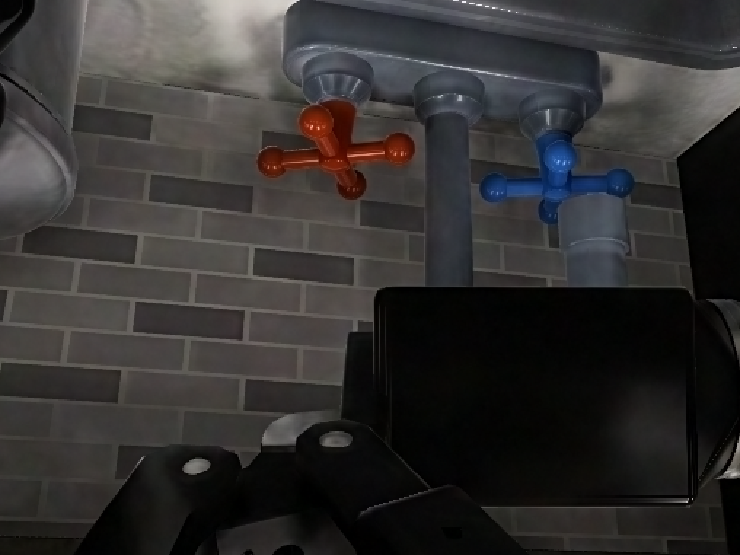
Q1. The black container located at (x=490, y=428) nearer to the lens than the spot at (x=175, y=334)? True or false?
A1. true

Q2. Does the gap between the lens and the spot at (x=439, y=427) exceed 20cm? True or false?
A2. false

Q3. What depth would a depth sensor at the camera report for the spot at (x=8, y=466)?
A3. 32.4cm

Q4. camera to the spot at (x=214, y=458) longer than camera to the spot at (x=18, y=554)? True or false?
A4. false

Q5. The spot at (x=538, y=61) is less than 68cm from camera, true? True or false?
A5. true

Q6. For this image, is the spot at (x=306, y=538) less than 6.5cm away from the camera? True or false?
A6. false

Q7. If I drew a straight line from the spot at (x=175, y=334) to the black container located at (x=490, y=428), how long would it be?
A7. 23.6cm

